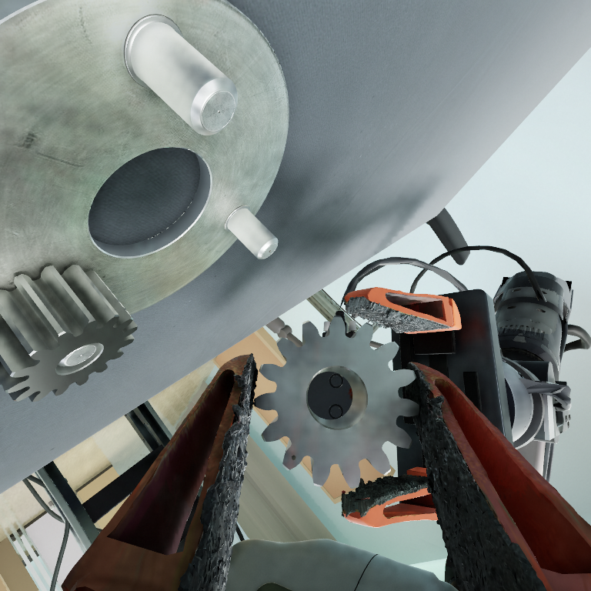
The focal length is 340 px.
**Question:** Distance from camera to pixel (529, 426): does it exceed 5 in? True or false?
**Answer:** true

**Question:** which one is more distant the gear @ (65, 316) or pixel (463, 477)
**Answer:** gear @ (65, 316)

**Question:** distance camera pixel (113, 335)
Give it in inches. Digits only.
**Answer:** 4.8

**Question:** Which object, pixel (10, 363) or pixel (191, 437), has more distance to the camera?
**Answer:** pixel (10, 363)

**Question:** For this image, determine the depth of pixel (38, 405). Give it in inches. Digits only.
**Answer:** 7.5

